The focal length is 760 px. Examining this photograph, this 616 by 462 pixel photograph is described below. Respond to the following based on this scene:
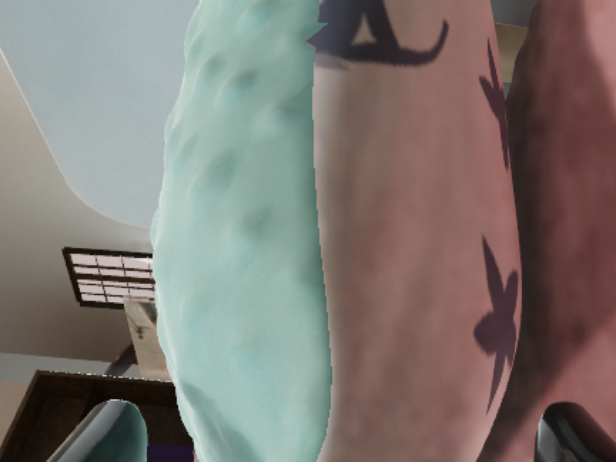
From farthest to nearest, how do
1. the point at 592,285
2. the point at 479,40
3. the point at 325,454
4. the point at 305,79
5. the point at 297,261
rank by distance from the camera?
1. the point at 479,40
2. the point at 592,285
3. the point at 305,79
4. the point at 297,261
5. the point at 325,454

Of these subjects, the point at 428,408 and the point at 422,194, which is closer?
the point at 428,408

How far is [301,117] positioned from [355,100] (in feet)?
0.05

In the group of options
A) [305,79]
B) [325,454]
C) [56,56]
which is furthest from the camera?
[56,56]

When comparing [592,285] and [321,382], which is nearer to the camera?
[321,382]

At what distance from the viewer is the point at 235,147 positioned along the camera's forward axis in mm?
154

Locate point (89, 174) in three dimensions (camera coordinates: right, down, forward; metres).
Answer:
(-0.159, -0.041, 0.548)

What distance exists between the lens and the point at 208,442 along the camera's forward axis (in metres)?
0.15

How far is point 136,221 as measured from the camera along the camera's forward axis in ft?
1.92

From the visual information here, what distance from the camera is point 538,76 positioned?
0.24 m

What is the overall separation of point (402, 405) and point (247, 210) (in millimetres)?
45

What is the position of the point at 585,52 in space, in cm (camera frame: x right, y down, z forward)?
(7.7, -5.0, 21.2)

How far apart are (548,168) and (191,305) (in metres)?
0.13

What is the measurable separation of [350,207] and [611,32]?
0.355ft

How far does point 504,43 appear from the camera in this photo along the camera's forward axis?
67.91 inches

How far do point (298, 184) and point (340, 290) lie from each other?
0.03m

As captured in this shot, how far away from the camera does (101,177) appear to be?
1.790 feet

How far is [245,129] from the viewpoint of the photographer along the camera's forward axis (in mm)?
156

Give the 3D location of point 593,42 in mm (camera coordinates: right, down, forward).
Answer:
(78, -52, 208)

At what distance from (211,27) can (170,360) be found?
8.2 cm

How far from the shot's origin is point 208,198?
149 millimetres

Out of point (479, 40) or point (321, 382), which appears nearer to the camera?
point (321, 382)

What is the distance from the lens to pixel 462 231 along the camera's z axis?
17.1cm
